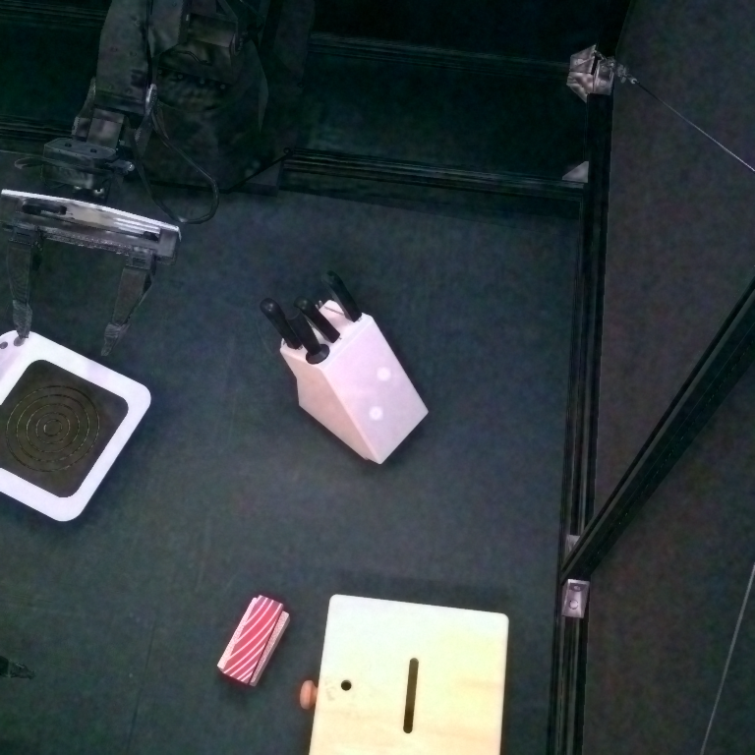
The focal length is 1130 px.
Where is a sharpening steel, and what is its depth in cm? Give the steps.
Position in the image: (297, 323)
Opposite edges: (286, 312), (322, 360)
Size in the image = √((322 − 286)² + (360 − 312)²) = 60 px
Actual size ≈ 5.6 cm
Depth = focal length × actual size / size in the image = 1130 × 5.6 / 60 = 105.5 cm
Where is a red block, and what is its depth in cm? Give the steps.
Position in the image: (253, 635)
Opposite edges: (234, 679), (273, 599)
Size in the image = √((273 − 234)² + (679 − 599)²) = 89 px
Actual size ≈ 7.7 cm
Depth = focal length × actual size / size in the image = 1130 × 7.7 / 89 = 97.8 cm
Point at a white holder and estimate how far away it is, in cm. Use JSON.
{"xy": [353, 382], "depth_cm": 103.5}
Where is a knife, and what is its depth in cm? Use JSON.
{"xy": [338, 294], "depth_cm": 100.5}
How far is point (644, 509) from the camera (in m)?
0.839
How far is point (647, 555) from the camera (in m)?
0.810
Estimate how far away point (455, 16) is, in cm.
126.5
